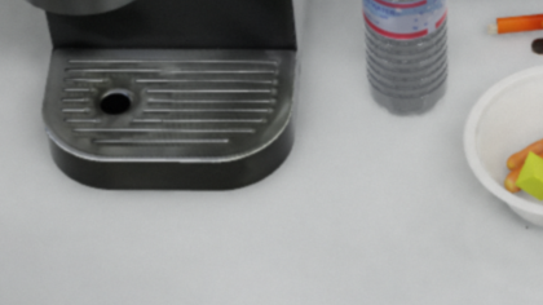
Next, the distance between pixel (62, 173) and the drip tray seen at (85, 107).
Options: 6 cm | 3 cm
6 cm
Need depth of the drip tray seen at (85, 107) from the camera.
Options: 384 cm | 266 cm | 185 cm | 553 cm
185 cm
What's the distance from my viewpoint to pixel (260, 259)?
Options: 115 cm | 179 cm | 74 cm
179 cm
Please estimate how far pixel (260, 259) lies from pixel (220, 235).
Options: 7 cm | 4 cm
4 cm
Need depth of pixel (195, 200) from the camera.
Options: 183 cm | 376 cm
183 cm
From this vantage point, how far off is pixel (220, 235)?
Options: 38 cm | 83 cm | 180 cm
180 cm
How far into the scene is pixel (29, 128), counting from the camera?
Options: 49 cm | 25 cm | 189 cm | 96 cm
189 cm
